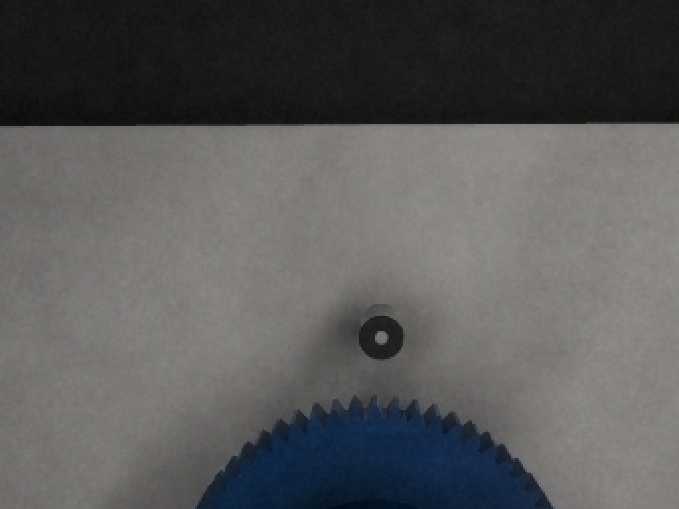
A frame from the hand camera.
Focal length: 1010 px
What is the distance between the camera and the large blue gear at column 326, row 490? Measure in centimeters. ~15.2 cm
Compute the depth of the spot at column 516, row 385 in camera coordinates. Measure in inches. ~7.6 in
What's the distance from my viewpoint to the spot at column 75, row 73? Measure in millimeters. ~198 mm
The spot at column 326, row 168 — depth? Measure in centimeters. ~19.1 cm
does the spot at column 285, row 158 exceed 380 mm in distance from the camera nope
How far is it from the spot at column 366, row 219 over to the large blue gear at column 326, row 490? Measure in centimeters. ~5.8 cm
